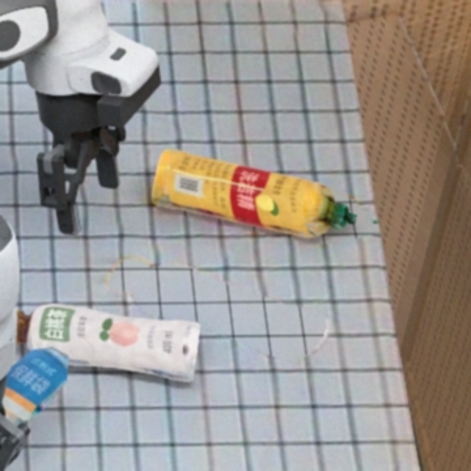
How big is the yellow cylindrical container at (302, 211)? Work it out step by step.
Real size ~ 20.3 cm
Edges: (155, 175), (333, 214)
Size in pixels = sqrt((333 - 155)**2 + (214 - 175)**2) = 182 px
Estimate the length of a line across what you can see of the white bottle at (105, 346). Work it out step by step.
Real size ~ 5.6 cm
Edges: (103, 366), (110, 314)
Size in pixels = sqrt((110 - 103)**2 + (366 - 314)**2) = 52 px
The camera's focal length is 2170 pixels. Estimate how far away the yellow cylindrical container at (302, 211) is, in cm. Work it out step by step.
Depth = focal length * real size / size in pixels = 2170 * 20.3 / 182 = 242.0 cm
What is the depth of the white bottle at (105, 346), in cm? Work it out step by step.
Depth = focal length * real size / size in pixels = 2170 * 5.6 / 52 = 233.7 cm
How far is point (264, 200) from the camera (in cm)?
242.1
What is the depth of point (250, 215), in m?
2.43
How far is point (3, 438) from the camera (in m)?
2.02
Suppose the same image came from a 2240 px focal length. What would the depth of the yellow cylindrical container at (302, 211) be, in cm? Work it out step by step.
Depth = focal length * real size / size in pixels = 2240 * 20.3 / 182 = 249.8 cm
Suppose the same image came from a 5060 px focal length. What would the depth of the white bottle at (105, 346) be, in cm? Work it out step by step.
Depth = focal length * real size / size in pixels = 5060 * 5.6 / 52 = 544.9 cm
